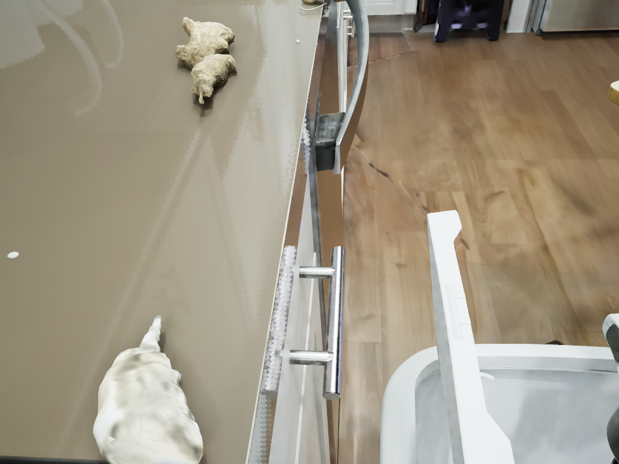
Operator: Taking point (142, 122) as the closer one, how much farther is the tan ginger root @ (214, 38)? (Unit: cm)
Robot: 5.2 centimeters.
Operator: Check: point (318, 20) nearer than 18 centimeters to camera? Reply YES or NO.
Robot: NO.
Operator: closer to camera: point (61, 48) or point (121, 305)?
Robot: Point (121, 305).
